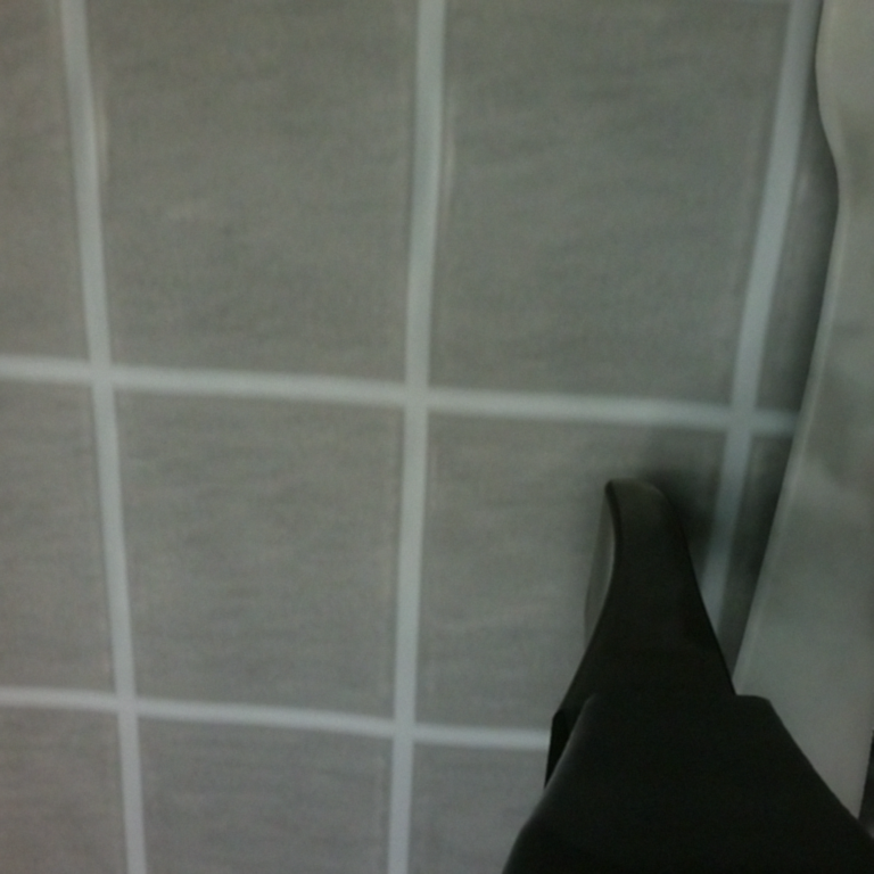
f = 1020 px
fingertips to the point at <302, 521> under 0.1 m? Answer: yes
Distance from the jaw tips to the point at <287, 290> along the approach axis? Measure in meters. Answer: approx. 0.013 m
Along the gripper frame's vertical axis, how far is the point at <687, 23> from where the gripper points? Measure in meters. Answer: 0.056 m up
